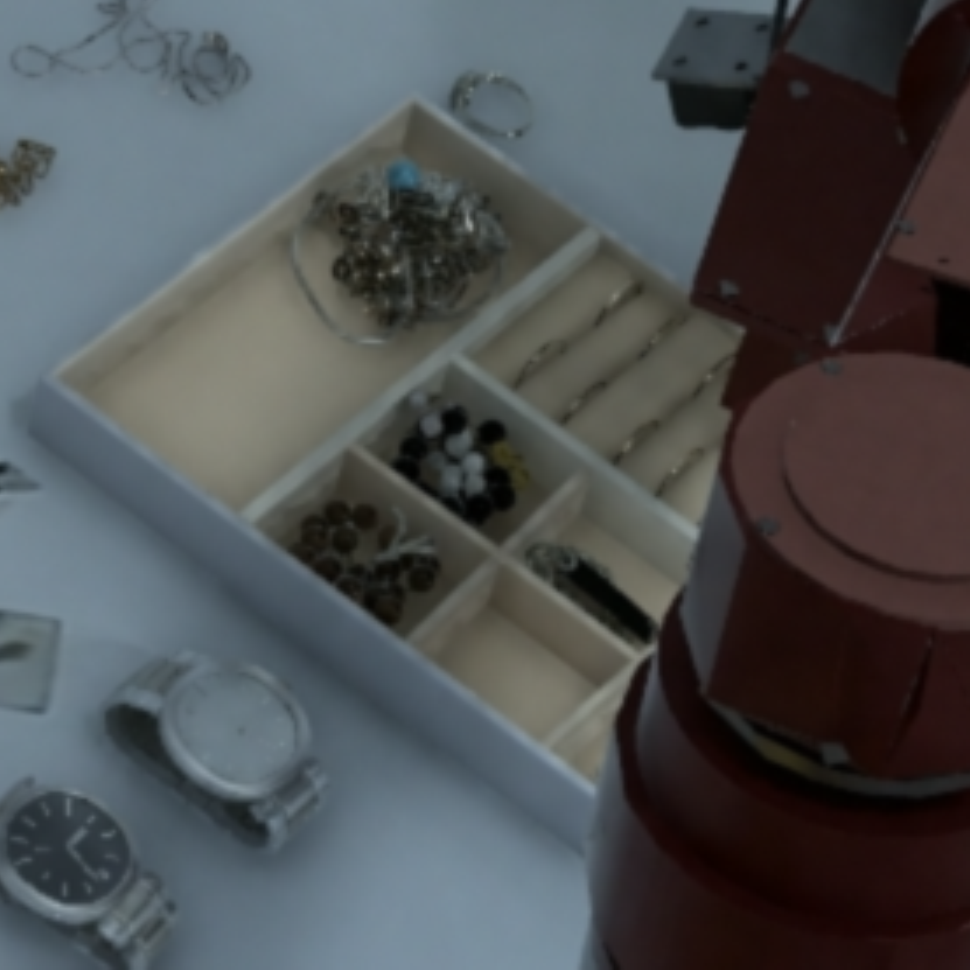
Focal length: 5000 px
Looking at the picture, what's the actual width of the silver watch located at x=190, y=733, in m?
The width across the silver watch located at x=190, y=733 works out to 0.04 meters.

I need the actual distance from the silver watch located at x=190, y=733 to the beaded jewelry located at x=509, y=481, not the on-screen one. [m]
Measured in 3D, the distance from the silver watch located at x=190, y=733 to the beaded jewelry located at x=509, y=481 is 0.13 meters.

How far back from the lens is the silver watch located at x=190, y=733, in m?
In camera coordinates, the silver watch located at x=190, y=733 has a depth of 1.19 meters.

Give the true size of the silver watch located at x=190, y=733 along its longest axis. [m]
The maximum extent of the silver watch located at x=190, y=733 is roughly 0.06 meters.

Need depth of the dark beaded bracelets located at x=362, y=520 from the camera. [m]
In camera coordinates, the dark beaded bracelets located at x=362, y=520 has a depth of 1.26 meters.

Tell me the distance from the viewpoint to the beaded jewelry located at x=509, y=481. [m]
The beaded jewelry located at x=509, y=481 appears at a camera distance of 1.28 meters.

